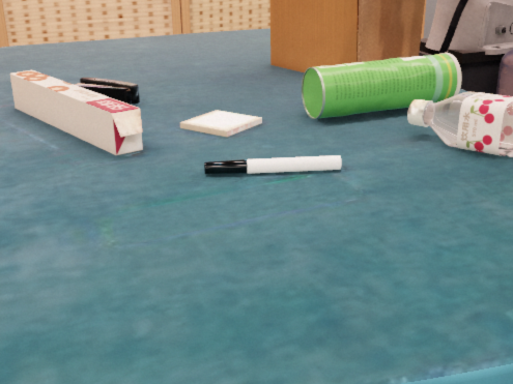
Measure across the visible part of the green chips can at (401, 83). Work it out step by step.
Actual size ≈ 21.3 cm
Edges: (301, 94), (456, 77)
Size in the image = √((456 - 301)² + (94 - 77)²) = 156 px
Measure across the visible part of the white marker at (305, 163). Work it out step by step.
Actual size ≈ 10.3 cm
Edges: (246, 166), (341, 162)
Size in the image = √((341 - 246)² + (166 - 162)²) = 95 px
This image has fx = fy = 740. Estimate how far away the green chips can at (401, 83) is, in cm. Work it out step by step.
Distance from the camera = focal length × actual size / size in the image = 740 × 21.3 / 156 = 101.0 cm
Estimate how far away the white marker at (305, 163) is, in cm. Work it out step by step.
Distance from the camera = focal length × actual size / size in the image = 740 × 10.3 / 95 = 80.2 cm
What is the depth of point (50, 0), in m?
2.035
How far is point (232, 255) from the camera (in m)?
0.620
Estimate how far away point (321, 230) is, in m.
0.661
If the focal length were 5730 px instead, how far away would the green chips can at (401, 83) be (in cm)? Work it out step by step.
Distance from the camera = focal length × actual size / size in the image = 5730 × 21.3 / 156 = 782.4 cm
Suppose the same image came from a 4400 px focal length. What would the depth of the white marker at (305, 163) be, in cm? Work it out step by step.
Distance from the camera = focal length × actual size / size in the image = 4400 × 10.3 / 95 = 477.1 cm
